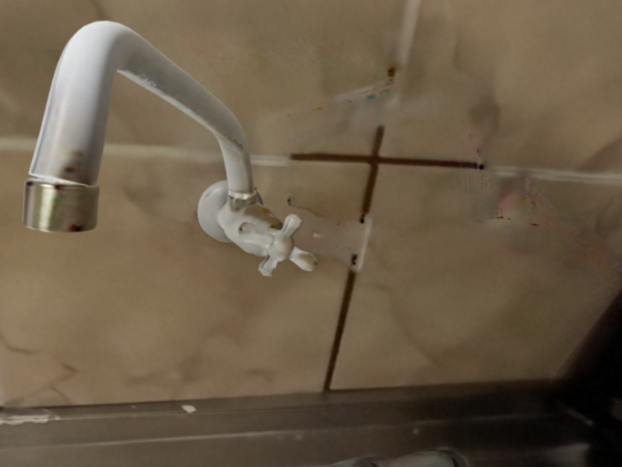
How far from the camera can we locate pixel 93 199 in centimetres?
20.0

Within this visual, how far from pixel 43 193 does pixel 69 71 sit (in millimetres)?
45

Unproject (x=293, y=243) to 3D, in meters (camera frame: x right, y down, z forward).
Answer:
(-0.013, 0.008, 0.413)

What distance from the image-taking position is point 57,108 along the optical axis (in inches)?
7.55

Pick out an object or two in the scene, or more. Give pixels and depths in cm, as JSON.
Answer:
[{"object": "tap cross handle", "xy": [260, 238], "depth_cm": 39.6}, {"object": "white tap spout", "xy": [82, 88], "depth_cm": 19.4}]

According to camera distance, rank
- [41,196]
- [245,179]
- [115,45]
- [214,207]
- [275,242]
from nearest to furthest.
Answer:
[41,196] < [115,45] < [275,242] < [245,179] < [214,207]

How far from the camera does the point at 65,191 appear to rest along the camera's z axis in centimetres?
19.0

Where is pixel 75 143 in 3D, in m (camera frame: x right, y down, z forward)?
(-0.082, -0.031, 0.192)

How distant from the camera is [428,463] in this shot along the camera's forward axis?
1.972ft

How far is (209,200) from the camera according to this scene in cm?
46.3

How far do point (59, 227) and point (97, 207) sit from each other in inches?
0.67

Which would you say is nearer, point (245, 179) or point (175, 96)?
point (175, 96)

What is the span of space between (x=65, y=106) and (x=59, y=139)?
0.01 metres

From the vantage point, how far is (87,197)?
19.6cm

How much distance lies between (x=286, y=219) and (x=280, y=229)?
2.2cm

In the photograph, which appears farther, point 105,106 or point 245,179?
point 245,179

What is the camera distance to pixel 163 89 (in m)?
0.27

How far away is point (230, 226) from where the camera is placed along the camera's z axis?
1.447 ft
